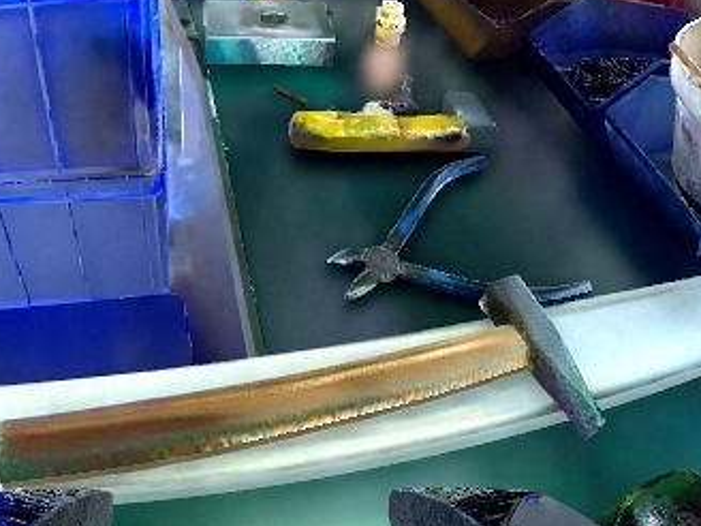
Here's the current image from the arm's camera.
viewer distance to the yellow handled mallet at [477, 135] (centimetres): 41
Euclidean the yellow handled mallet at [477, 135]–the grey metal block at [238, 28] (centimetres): 20
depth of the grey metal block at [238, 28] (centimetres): 45
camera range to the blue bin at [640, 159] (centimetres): 39
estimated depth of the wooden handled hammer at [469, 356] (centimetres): 26
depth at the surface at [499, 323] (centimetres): 29
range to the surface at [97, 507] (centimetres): 15
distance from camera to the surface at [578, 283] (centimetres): 34
